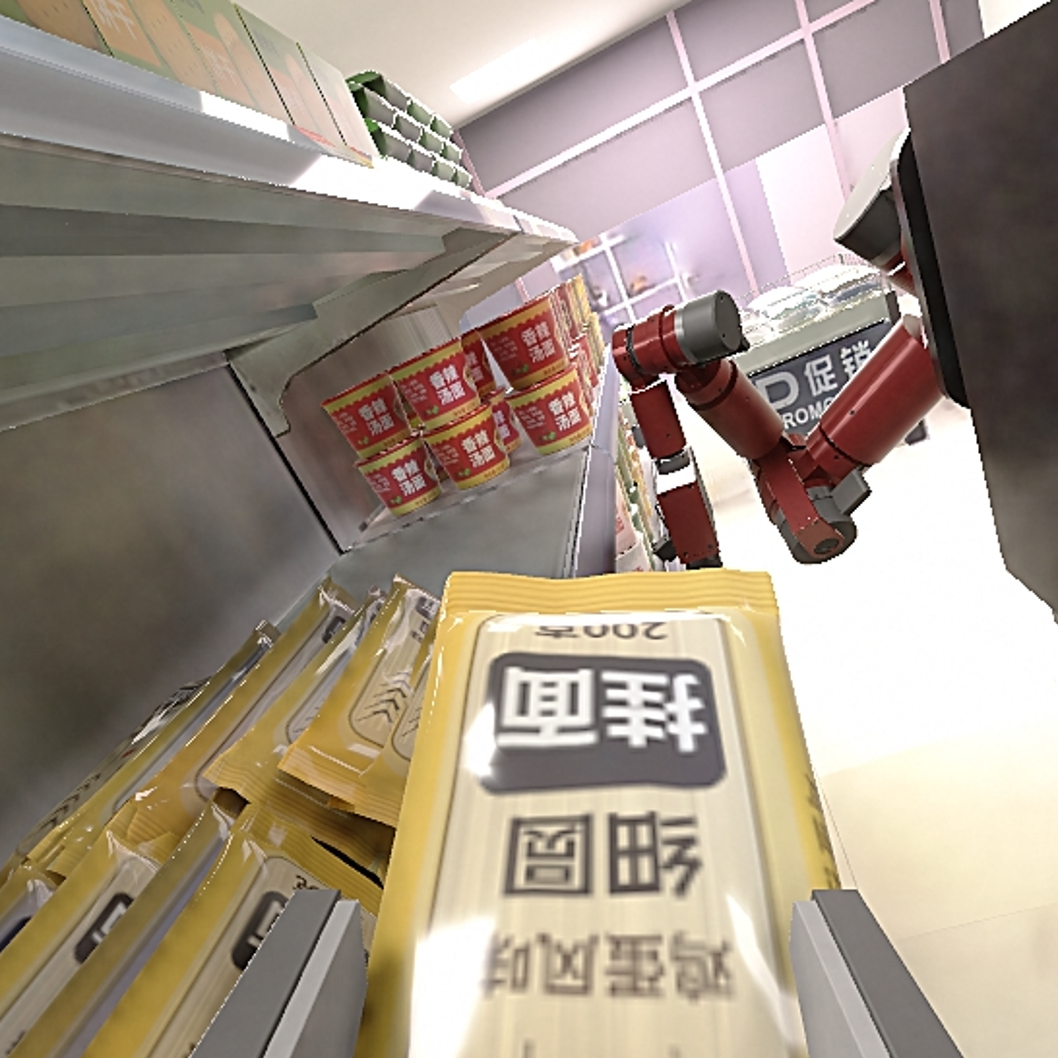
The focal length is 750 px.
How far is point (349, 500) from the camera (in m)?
1.15
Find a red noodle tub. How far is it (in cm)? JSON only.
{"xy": [378, 431], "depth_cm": 107.4}
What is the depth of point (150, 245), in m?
0.33
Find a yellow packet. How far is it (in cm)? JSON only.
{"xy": [388, 652], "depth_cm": 38.0}
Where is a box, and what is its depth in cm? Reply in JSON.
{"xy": [297, 99], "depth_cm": 37.6}
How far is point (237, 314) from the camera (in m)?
0.73
